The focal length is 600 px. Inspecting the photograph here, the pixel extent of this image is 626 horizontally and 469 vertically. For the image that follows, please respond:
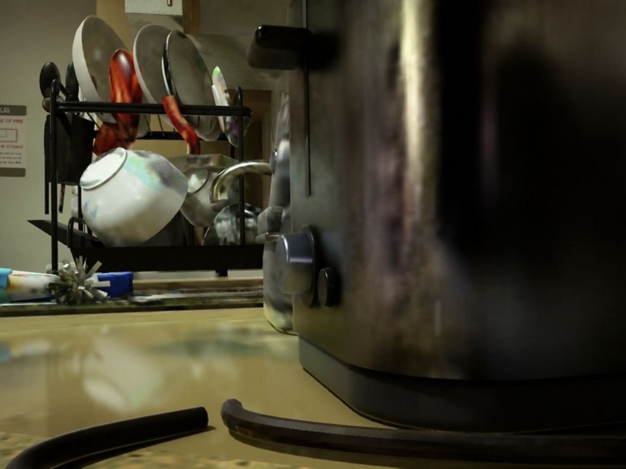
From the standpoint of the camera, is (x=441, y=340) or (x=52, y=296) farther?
(x=52, y=296)

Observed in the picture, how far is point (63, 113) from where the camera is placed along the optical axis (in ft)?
3.789

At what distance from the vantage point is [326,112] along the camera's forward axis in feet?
0.620

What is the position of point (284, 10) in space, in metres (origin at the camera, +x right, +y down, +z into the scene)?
(-0.066, -0.520, 1.385)

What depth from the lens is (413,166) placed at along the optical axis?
15.5 centimetres

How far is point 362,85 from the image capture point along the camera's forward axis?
0.544ft

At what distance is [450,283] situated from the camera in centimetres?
15.1

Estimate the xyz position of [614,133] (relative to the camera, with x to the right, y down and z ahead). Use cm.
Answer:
(7.9, -2.7, 15.7)

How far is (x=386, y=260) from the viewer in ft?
0.523

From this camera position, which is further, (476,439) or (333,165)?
(333,165)

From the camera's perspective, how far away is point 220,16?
4.651ft

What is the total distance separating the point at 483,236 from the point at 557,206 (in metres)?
0.021

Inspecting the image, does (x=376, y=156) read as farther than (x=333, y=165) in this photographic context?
No

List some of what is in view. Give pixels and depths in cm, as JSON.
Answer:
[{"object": "dish brush", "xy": [63, 283], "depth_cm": 50.0}]

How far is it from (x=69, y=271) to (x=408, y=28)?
41.1 cm

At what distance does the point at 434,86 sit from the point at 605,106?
0.046m

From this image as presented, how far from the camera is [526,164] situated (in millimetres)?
151

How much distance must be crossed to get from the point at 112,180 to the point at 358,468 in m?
1.039
